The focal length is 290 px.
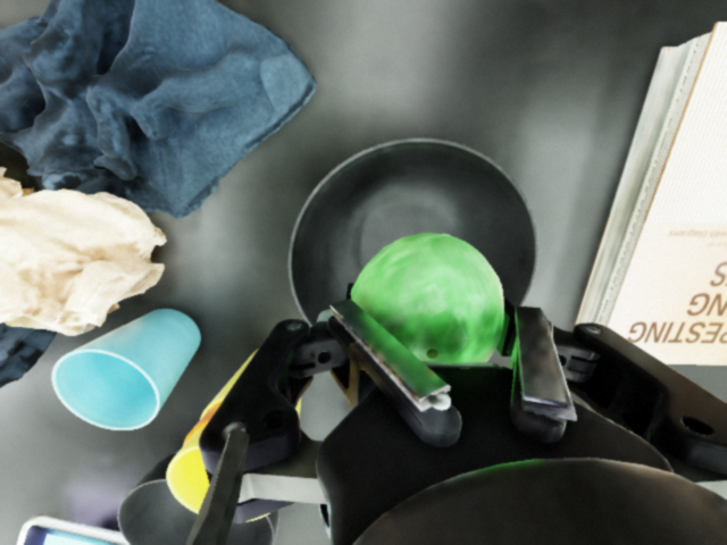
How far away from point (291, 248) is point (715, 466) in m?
0.193

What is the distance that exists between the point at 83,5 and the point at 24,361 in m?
0.268

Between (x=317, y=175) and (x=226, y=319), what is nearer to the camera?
(x=317, y=175)

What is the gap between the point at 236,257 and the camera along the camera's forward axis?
10.56 inches

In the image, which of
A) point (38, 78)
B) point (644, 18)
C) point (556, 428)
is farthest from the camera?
point (644, 18)

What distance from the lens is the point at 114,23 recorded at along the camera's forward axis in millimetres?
199

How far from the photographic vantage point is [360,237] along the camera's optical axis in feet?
0.834

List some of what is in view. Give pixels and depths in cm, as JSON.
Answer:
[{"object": "light blue cup", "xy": [114, 372], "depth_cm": 25.9}, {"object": "cream cloth", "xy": [67, 275], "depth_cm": 21.2}]

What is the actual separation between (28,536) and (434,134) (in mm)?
651

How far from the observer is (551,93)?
0.220 m

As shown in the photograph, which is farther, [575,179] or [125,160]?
[575,179]

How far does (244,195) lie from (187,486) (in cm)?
22.4

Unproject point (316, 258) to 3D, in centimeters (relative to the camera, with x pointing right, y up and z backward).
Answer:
(-3.8, 1.1, -23.4)

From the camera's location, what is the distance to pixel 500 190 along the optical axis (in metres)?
0.197

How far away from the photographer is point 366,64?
8.41 inches

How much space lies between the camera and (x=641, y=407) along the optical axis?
0.099 metres

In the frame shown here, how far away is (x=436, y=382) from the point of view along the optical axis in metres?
0.076

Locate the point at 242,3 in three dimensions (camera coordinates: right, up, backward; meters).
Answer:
(-0.084, 0.185, -0.201)
